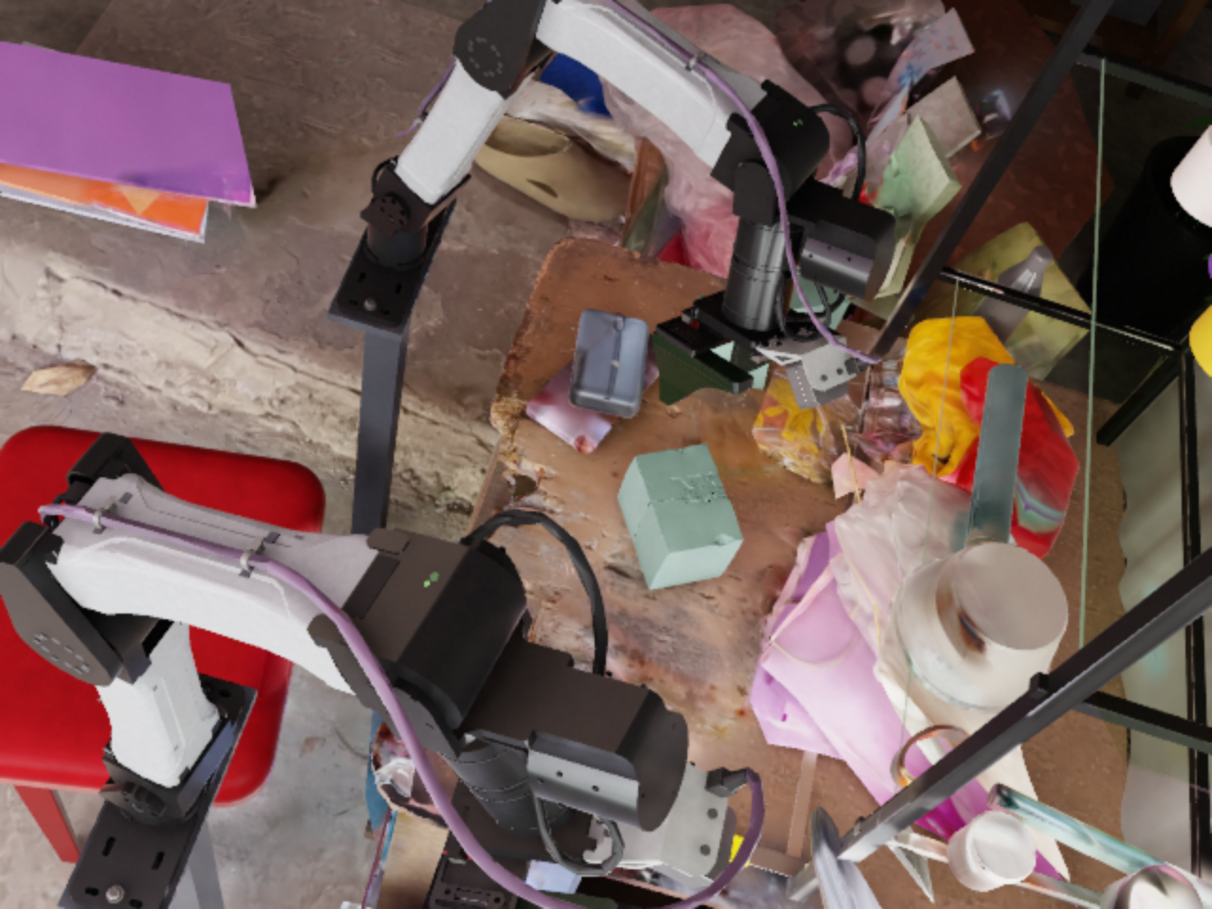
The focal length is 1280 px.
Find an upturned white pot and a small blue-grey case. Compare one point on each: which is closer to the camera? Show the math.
Upturned white pot: at (981, 612), depth ≈ 100.0 cm
Small blue-grey case: at (612, 339), depth ≈ 134.1 cm
Comparison: 100.0 < 134.1
Answer: upturned white pot
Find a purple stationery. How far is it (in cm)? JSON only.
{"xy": [196, 144], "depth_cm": 197.4}
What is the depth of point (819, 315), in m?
1.08
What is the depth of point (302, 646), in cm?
59.1
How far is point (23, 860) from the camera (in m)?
1.66
